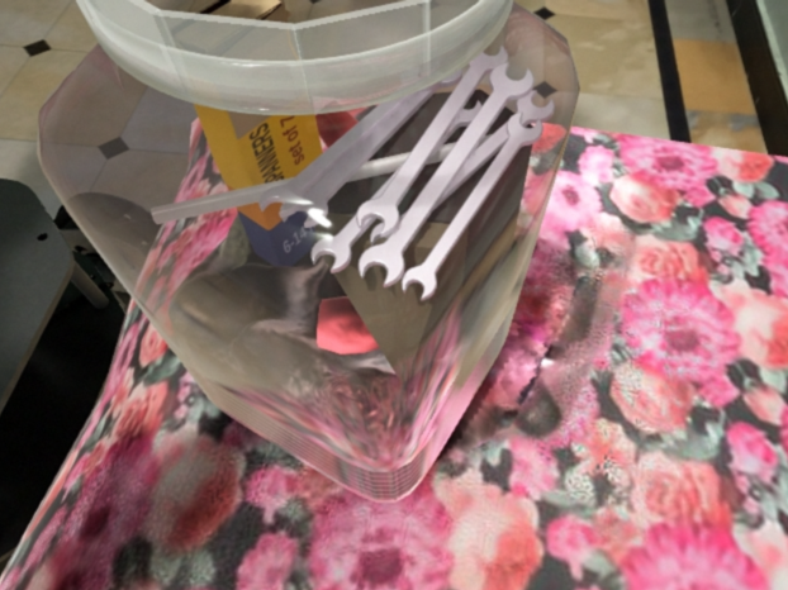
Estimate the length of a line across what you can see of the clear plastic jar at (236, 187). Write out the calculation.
Actual span ≈ 16.5 cm
Edges: (38, 126), (525, 276)
Apparent span = √((525 - 38)² + (276 - 126)²) = 510 px
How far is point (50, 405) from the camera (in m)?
0.786
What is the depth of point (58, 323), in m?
0.851
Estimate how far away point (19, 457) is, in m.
0.748
